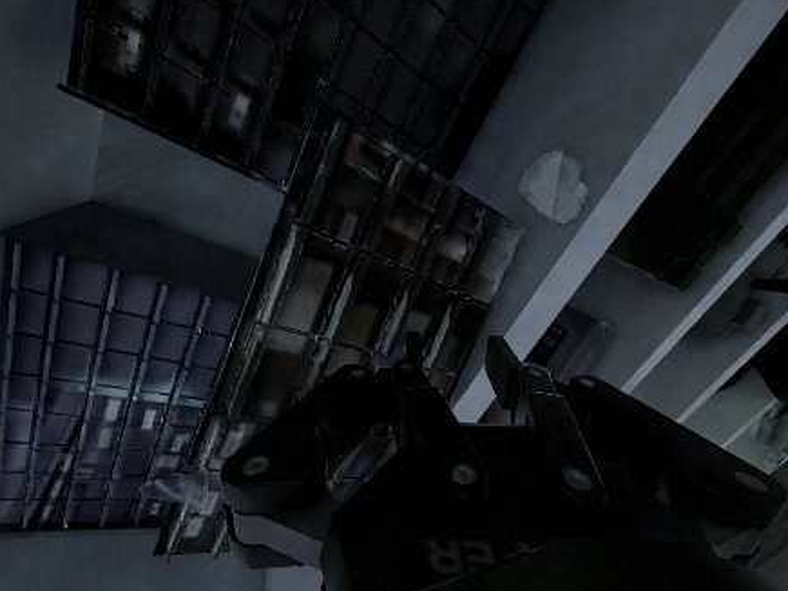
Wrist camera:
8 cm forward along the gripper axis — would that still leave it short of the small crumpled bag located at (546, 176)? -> Yes
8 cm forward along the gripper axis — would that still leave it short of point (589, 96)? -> Yes
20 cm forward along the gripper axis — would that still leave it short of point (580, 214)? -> No
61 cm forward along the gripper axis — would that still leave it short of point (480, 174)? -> No
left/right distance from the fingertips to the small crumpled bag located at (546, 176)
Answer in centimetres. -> Right: 10 cm
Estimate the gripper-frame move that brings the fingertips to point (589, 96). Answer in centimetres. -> Right: 13 cm, then up: 16 cm, then forward: 15 cm
